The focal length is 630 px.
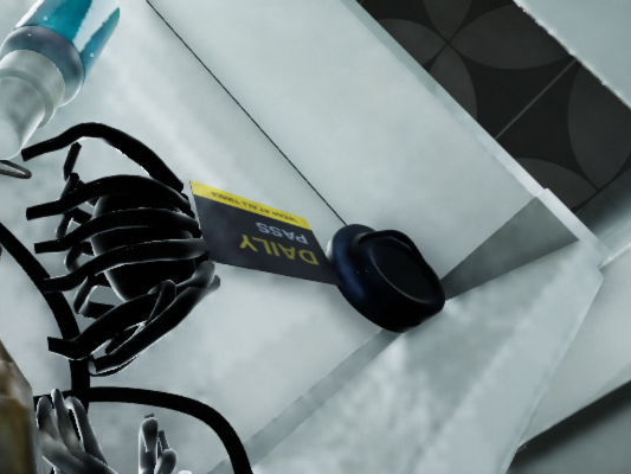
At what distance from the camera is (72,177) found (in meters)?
0.166

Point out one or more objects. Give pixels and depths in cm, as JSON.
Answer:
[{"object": "daily pass card", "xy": [232, 235], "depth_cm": 21.9}]

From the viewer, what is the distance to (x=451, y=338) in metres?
0.181

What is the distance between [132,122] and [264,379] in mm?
110

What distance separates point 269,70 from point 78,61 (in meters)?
0.097

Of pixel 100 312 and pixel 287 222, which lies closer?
pixel 100 312

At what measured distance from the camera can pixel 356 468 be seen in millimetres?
115

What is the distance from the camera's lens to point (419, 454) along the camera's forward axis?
0.346 ft

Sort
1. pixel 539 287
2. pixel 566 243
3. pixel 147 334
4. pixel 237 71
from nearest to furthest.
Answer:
pixel 147 334 → pixel 539 287 → pixel 566 243 → pixel 237 71

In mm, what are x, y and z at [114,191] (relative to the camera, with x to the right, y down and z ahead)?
(-54, -12, 165)

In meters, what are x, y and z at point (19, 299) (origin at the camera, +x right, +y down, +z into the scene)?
(-0.075, 0.016, 0.157)

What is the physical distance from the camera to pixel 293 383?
194mm

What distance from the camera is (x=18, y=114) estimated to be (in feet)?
0.554

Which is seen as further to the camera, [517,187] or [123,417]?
[517,187]

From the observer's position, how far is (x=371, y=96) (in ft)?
0.830

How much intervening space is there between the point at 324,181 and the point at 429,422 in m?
0.167

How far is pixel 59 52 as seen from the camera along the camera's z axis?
0.191 meters

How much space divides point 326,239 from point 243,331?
7.3cm
